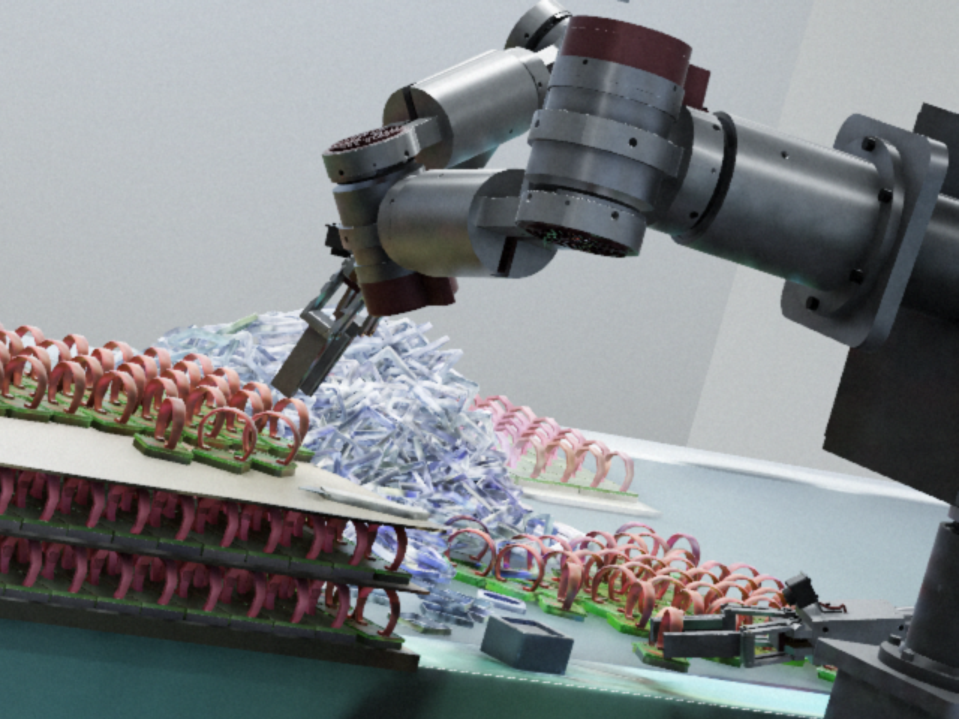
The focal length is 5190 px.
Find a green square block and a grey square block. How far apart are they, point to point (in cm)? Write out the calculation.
Green square block: pixel (234, 463), depth ~ 424.7 cm
Grey square block: pixel (544, 647), depth ~ 441.6 cm
Gap in the image plane ~ 30.9 cm
Depth gap = 441.6 - 424.7 = 16.9 cm
Total distance = sqrt(gap in the image plane**2 + depth gap**2) = sqrt(30.9**2 + 16.9**2) = 35.2 cm
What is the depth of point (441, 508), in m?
4.861
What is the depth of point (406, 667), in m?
4.258
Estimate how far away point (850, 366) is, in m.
3.954
